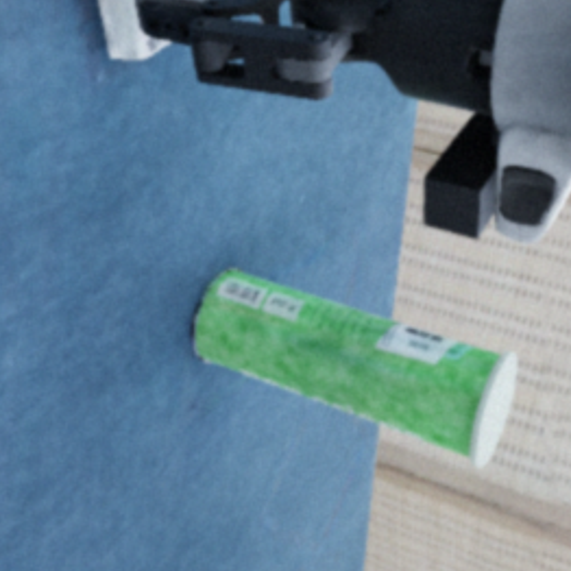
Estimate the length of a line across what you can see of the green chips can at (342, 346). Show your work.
True size ≈ 6.1 cm
Opposite edges: (324, 402), (355, 309)
Apparent size = √((355 - 324)² + (402 - 309)²) = 98 px
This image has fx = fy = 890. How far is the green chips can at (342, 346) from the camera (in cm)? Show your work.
Distance = focal length × true size / apparent size = 890 × 6.1 / 98 = 55.4 cm
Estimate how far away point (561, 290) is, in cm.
132.0
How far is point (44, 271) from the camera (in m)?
0.453
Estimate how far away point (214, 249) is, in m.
0.594
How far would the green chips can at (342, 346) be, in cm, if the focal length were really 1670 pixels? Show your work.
Distance = focal length × true size / apparent size = 1670 × 6.1 / 98 = 103.9 cm
